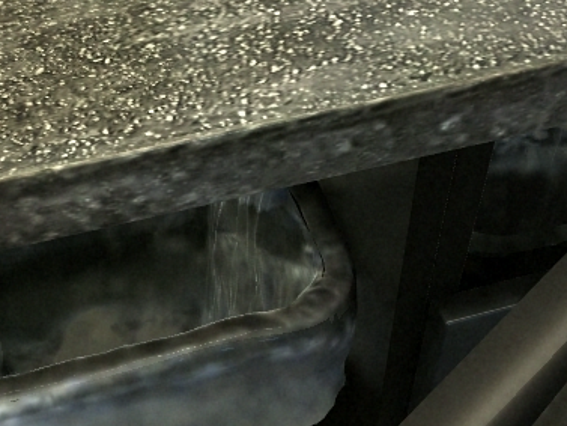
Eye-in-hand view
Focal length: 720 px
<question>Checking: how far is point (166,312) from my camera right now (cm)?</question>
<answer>91.6 cm</answer>
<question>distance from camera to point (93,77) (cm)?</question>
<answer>29.1 cm</answer>
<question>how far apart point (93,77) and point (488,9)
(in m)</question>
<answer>0.172 m</answer>
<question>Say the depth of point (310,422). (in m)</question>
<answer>0.528 m</answer>
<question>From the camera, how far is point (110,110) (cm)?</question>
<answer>27.4 cm</answer>
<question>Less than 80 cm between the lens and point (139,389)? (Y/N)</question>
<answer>Y</answer>
